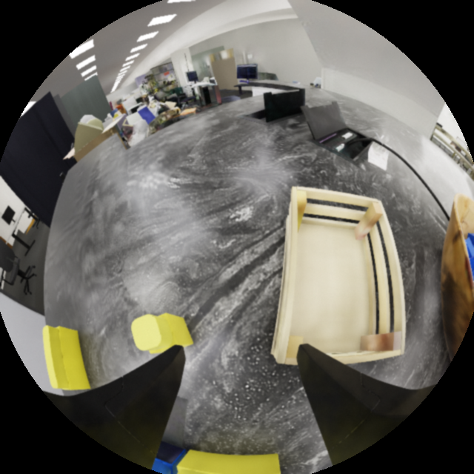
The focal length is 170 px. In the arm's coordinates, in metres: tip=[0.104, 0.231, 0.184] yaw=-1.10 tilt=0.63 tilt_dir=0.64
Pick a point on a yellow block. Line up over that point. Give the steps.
Yellow block: pixel (74, 341)
Going straight down, the gripper lands at: (250, 343)
Offset right in the picture ≈ -0.260 m
Offset up in the picture ≈ -0.048 m
Picture right, in the arm's axes = (cos(yaw), sin(yaw)) = (cos(-1.10), sin(-1.10)) = (0.454, -0.891)
Picture up, in the arm's axes = (-sin(yaw), cos(yaw)) = (0.891, 0.454)
Move = offset right × picture right + offset up × picture up = -0.260 × (0.454, -0.891) + (-0.048) × (0.891, 0.454) = (-0.161, 0.210) m
Goal = tip + move = (0.104, 0.231) + (-0.161, 0.210) = (-0.057, 0.441) m
Distance to move = √((-0.161)² + 0.210²) = 0.265 m
Lined up to begin with (within 0.02 m)? 0.265 ≥ 0.02, so no
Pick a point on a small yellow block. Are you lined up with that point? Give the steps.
Small yellow block: pixel (170, 329)
Going straight down, the gripper lands at: (250, 343)
Offset right in the picture ≈ -0.067 m
Offset up in the picture ≈ 0.012 m
Picture right, in the arm's axes = (cos(yaw), sin(yaw)) = (cos(-1.10), sin(-1.10)) = (0.454, -0.891)
Picture up, in the arm's axes = (-sin(yaw), cos(yaw)) = (0.891, 0.454)
Move = offset right × picture right + offset up × picture up = -0.067 × (0.454, -0.891) + 0.012 × (0.891, 0.454) = (-0.020, 0.065) m
Goal = tip + move = (0.104, 0.231) + (-0.020, 0.065) = (0.084, 0.296) m
Distance to move = √((-0.020)² + 0.065²) = 0.068 m
Lined up (within 0.02 m)? 0.068 ≥ 0.02, so no
